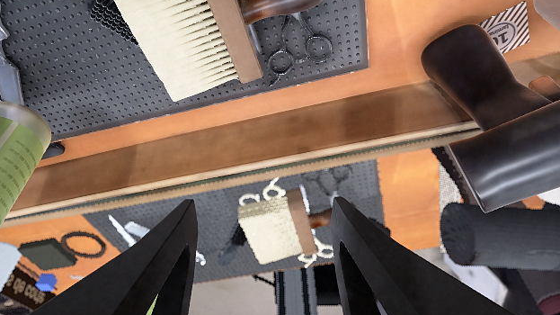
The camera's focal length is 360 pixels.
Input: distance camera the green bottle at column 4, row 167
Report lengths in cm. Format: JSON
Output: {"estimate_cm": 24.4}
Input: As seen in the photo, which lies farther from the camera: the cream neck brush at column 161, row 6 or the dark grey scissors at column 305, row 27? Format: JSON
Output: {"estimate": "dark grey scissors"}
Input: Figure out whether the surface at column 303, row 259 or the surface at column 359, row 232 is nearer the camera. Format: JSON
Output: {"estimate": "surface at column 359, row 232"}
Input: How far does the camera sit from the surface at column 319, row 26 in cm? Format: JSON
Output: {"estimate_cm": 32.7}
